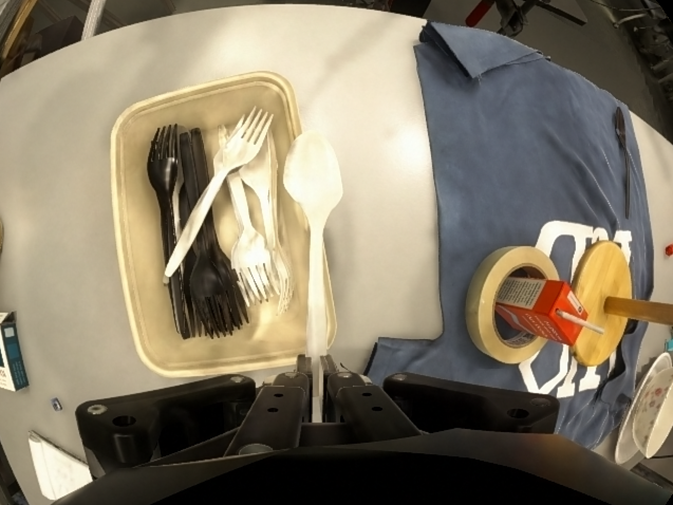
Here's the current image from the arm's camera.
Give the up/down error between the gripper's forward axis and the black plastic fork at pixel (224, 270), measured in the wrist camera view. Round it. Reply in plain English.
Around 5 cm up, I think.
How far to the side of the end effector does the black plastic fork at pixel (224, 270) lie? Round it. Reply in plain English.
Best guess: 7 cm left.
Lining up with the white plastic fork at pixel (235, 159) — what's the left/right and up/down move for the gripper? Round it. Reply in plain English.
The offset is 6 cm left and 14 cm up.
